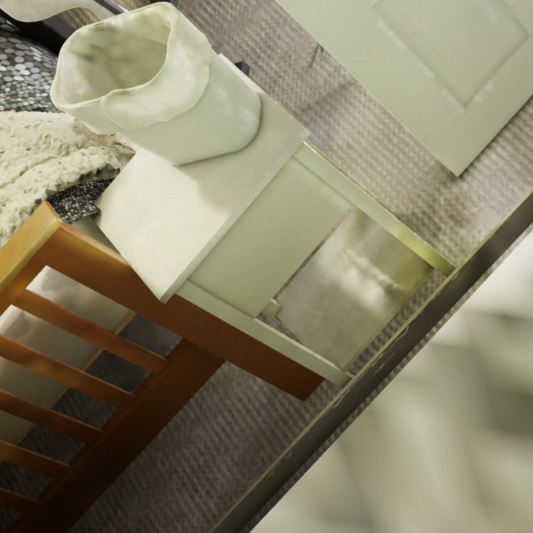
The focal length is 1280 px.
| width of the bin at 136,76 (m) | 0.23 |
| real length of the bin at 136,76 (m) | 0.33 |
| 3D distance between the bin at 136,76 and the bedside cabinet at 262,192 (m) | 0.32 |
